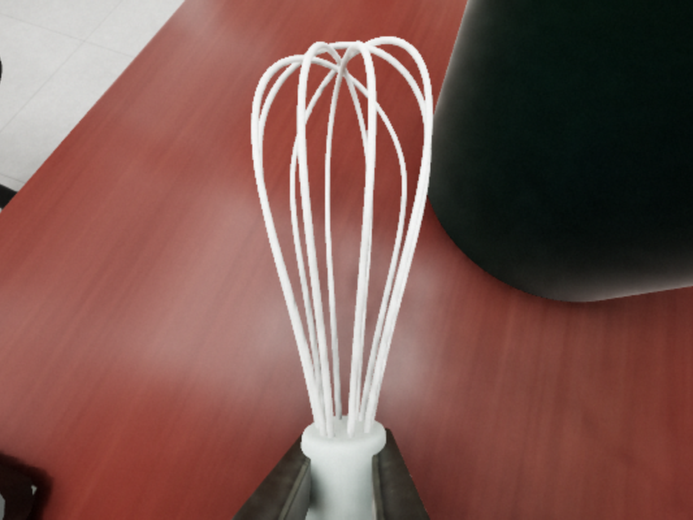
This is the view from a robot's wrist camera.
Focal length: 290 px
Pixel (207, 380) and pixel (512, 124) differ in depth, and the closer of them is pixel (512, 124).
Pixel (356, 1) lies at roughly twenty-one centimetres from the camera.
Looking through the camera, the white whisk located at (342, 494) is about six centimetres away.
